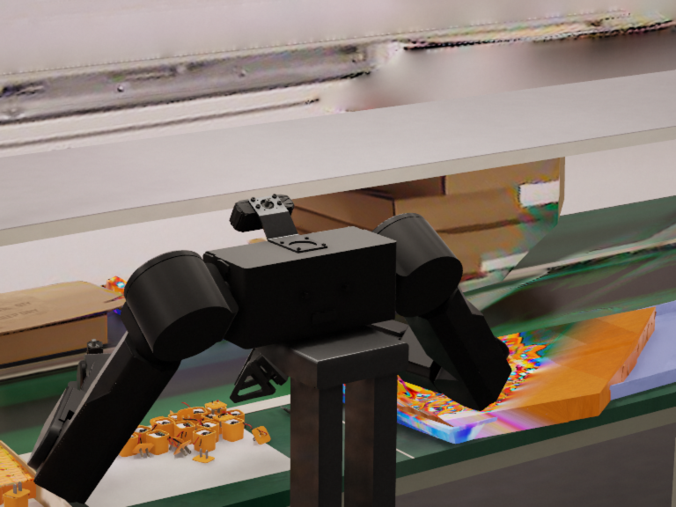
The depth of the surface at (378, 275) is 2.86 metres.
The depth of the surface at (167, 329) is 2.68 metres.
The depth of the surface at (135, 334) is 2.76 metres.
